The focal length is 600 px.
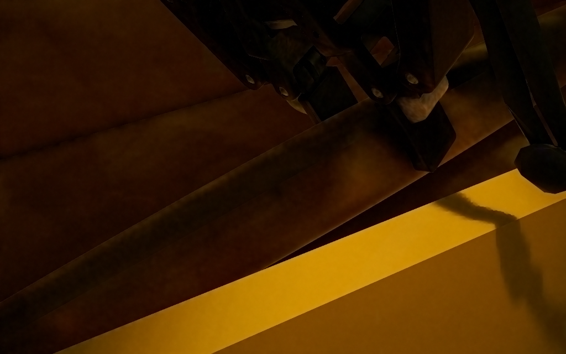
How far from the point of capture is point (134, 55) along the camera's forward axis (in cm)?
32.3

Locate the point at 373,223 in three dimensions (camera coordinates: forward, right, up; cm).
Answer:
(25.3, 3.8, -2.0)

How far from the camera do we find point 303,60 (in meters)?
0.249

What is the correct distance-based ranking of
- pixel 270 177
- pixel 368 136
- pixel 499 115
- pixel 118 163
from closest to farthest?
pixel 270 177 < pixel 368 136 < pixel 499 115 < pixel 118 163

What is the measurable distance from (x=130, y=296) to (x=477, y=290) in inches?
3.85

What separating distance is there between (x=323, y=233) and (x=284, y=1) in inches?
3.23

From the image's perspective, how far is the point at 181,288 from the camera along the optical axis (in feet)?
0.593

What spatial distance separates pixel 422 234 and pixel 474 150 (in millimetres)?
193

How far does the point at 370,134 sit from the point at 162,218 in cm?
8.4

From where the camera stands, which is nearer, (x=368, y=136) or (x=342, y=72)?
(x=368, y=136)

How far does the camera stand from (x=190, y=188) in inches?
11.16

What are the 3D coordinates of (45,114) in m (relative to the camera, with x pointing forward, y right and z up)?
(0.316, -0.125, 0.033)

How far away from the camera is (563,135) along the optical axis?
92 mm

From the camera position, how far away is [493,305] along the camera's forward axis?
12.9 cm

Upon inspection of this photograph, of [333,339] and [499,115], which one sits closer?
[333,339]

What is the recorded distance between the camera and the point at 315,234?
0.213m

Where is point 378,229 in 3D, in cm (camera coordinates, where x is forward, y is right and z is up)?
(11.7, 1.9, -1.0)

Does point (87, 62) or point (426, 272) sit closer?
point (426, 272)

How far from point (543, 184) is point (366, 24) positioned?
113 mm

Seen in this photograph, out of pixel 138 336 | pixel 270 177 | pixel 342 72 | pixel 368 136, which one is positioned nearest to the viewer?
pixel 138 336

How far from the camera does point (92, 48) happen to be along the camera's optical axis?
1.019ft

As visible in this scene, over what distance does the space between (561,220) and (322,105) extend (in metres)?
0.140

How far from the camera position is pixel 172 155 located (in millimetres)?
309
